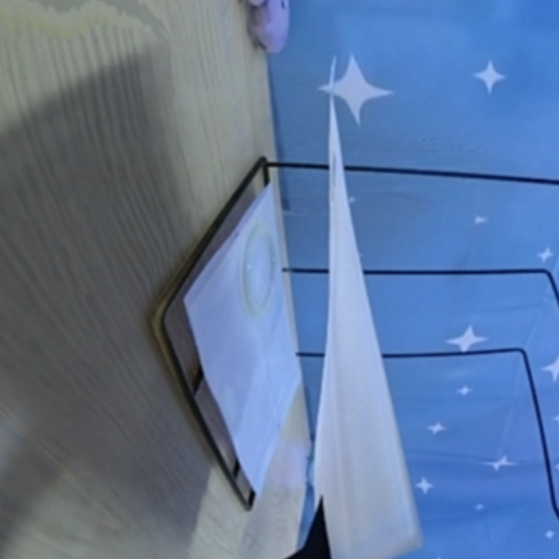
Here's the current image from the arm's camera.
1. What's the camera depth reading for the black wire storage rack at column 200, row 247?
0.227 meters
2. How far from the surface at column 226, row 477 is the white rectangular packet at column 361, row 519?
0.268 meters
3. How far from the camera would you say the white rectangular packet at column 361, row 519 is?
0.051 meters
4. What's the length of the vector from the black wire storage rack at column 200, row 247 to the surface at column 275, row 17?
0.199 meters
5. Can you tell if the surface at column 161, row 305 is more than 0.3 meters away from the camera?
No
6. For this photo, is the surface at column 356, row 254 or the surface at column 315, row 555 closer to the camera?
The surface at column 356, row 254
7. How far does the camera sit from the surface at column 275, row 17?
0.269 meters
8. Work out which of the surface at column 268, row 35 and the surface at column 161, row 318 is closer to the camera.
The surface at column 161, row 318
